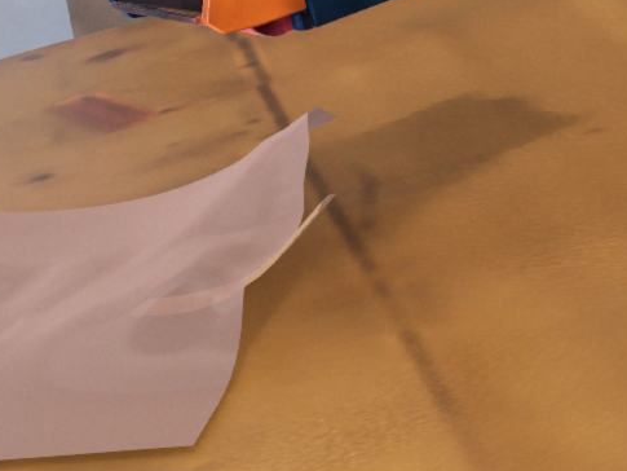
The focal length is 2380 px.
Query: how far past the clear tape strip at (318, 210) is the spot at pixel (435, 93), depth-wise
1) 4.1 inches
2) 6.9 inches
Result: 2
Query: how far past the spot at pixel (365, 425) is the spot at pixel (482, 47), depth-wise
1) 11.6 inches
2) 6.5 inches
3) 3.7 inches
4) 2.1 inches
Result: 1
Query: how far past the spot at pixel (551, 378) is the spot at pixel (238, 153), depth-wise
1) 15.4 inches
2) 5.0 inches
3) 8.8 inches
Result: 3
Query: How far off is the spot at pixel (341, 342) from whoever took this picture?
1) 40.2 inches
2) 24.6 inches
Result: 2
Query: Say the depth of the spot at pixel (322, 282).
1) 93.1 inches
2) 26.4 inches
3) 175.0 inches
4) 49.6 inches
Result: 2
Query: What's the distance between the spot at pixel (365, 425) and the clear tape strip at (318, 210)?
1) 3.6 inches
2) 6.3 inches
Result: 1
